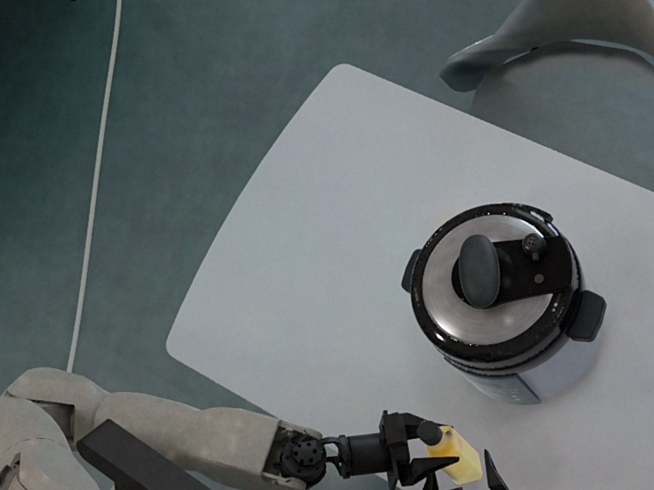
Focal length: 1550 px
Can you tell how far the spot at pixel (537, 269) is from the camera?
Around 7.3 feet.
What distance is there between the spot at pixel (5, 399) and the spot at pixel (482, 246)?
It comes to 2.4 feet.
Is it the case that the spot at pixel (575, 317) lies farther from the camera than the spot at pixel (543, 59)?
No
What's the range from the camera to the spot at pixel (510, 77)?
Roughly 9.9 feet from the viewpoint.
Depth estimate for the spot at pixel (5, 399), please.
Close to 7.5 feet.
